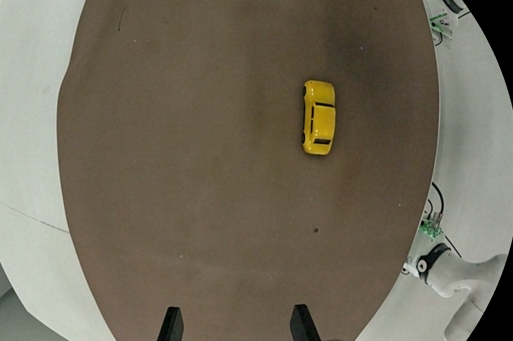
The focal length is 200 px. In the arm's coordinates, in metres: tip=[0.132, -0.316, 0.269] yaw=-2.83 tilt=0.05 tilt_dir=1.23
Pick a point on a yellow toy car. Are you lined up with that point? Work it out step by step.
Yellow toy car: at (316, 99)
Going straight down, the gripper lands at: (237, 197)
Gap right in the picture ~ 0.108 m
Gap up in the picture ~ 0.148 m
Picture right, in the arm's axes = (cos(yaw), sin(yaw)) = (cos(-2.83), sin(-2.83)) = (-0.952, -0.307)
Picture up, in the arm's axes = (-sin(yaw), cos(yaw)) = (0.307, -0.952)
Move = gap right * picture right + gap up * picture up = 0.108 * (-0.952, -0.307) + 0.148 * (0.307, -0.952) = (-0.057, -0.174) m
Goal = tip + move = (0.132, -0.316) + (-0.057, -0.174) = (0.075, -0.490) m
Distance to move = sqrt((-0.057)**2 + (-0.174)**2) = 0.183 m
Lined up (within 0.02 m)? 0.183 >= 0.02, so no
